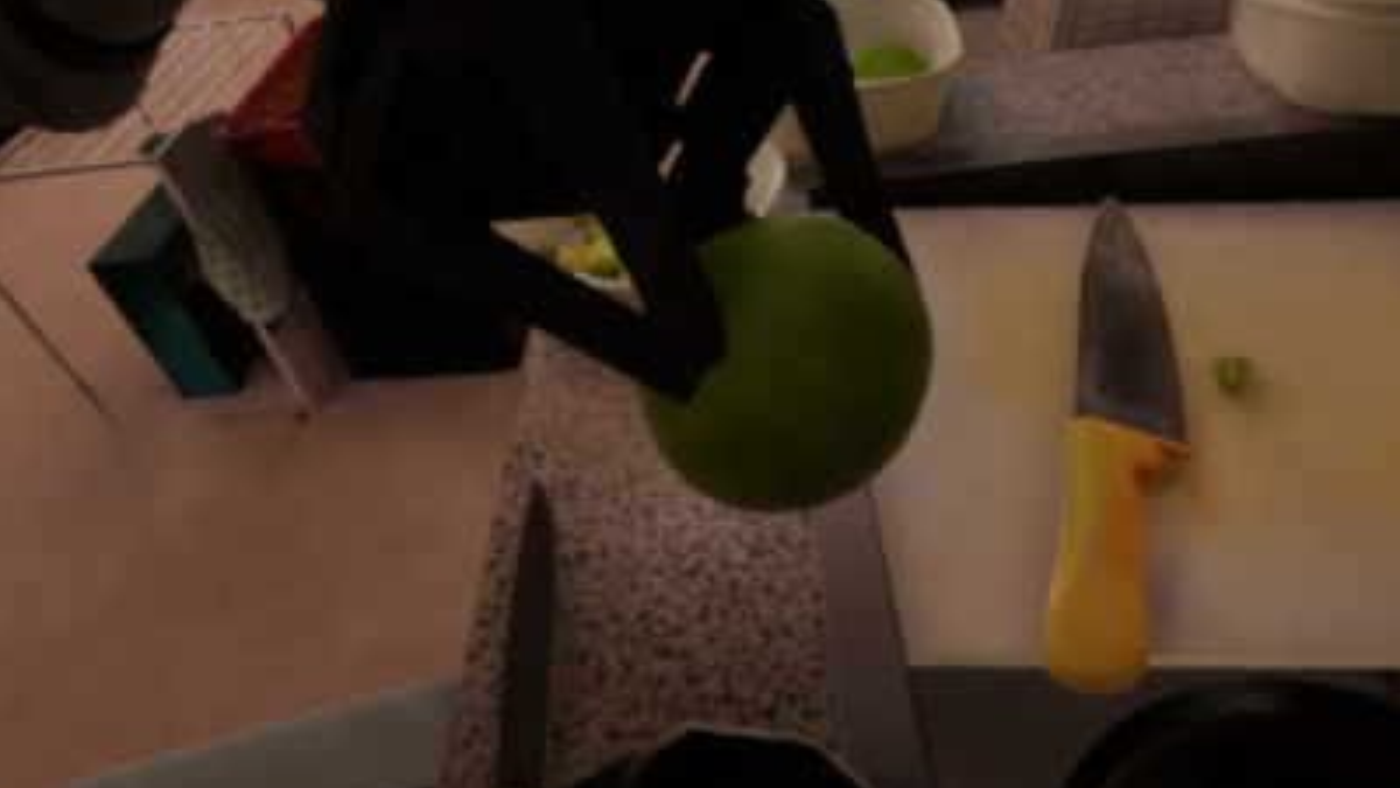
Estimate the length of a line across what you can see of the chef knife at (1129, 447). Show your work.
Physical size ≈ 4.9 cm
Edges: (1064, 441), (1196, 455)
Size in pixels = √((1196 - 1064)² + (455 - 441)²) = 133 px
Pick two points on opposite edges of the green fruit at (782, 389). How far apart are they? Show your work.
Physical size ≈ 5.3 cm
Edges: (730, 507), (855, 227)
Size in pixels = √((855 - 730)² + (507 - 227)²) = 307 px
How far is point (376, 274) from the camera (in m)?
1.47
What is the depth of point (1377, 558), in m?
0.30
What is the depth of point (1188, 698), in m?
0.32
